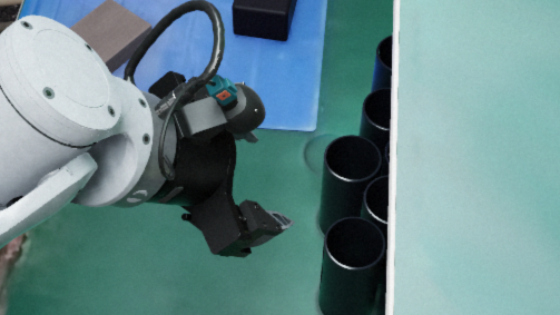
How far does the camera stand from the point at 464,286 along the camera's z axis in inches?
16.97

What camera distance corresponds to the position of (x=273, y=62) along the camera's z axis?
1.023 meters

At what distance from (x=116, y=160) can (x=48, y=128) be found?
7.9 cm

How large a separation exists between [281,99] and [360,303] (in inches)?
11.04

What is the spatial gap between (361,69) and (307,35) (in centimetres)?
7.8

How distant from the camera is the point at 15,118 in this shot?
466 mm

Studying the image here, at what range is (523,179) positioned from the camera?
467 mm

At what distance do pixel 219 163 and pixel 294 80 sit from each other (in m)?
0.413

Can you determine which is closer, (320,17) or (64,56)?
(64,56)

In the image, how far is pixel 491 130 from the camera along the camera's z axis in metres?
0.485

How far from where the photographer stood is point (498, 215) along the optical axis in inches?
17.88

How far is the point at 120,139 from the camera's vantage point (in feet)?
1.771

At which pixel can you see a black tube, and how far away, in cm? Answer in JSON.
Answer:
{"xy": [353, 276], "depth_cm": 75.7}

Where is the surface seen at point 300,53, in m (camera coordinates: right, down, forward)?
(0.023, -0.118, 1.031)

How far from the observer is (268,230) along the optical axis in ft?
2.054

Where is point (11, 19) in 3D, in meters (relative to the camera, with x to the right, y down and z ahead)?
(-0.677, -0.349, 2.293)
